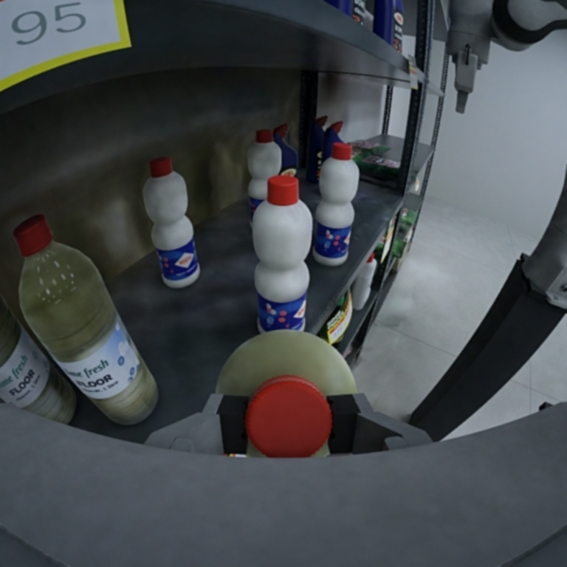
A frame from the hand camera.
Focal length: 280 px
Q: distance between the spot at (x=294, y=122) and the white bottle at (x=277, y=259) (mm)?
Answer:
roughly 732mm
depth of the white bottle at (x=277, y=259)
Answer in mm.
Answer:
roughly 286mm
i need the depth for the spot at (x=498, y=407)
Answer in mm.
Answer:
roughly 1080mm
